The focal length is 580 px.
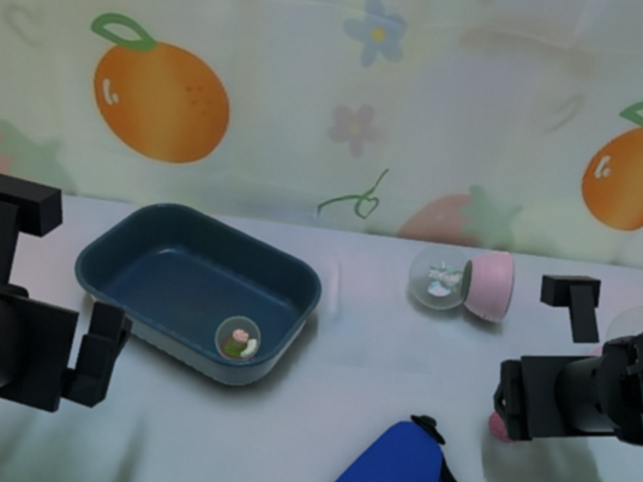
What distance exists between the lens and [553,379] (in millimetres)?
476

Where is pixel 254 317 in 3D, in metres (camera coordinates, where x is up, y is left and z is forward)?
(-0.087, 0.076, 0.668)

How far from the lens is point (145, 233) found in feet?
2.315

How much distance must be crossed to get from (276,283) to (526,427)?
1.047 ft

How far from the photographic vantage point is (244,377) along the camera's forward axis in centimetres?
58.0

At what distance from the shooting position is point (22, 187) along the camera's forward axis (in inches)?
14.24

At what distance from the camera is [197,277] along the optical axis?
702 millimetres

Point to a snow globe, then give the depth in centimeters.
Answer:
(448,288), 66.3 centimeters

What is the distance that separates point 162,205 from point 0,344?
1.234 ft

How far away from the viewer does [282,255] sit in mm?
665

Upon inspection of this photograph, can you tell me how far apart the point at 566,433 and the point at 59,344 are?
0.385 metres

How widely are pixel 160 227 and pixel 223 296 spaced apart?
0.119 meters

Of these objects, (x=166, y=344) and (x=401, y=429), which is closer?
(x=401, y=429)

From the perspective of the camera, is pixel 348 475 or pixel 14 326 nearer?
pixel 14 326

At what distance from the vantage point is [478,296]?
0.667m

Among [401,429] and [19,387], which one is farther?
[401,429]

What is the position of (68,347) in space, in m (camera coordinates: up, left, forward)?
(-0.066, 0.158, 0.366)

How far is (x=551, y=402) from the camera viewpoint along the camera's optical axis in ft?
1.542

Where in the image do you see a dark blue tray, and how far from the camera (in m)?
[156,264], 0.710 m
